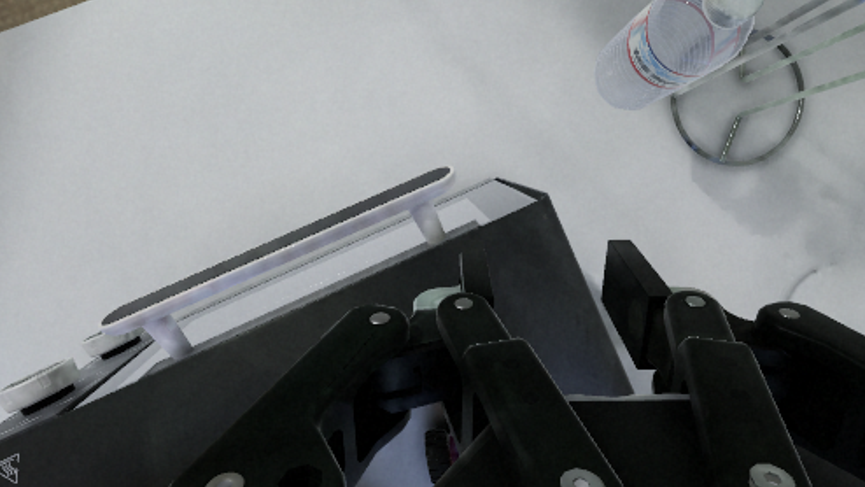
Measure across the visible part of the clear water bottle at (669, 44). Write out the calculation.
Real size: about 6.0 cm
Edges: (647, 7), (693, 82)
Apparent size = sqrt((693 - 647)^2 + (82 - 7)^2) = 88 px
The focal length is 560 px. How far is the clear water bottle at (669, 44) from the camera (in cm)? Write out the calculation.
Depth = focal length * real size / apparent size = 560 * 6.0 / 88 = 38.2 cm
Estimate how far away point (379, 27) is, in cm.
49.0
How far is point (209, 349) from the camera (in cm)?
29.5
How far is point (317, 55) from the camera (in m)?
0.49
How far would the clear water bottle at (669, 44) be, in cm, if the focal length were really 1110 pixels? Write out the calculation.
Depth = focal length * real size / apparent size = 1110 * 6.0 / 88 = 75.7 cm
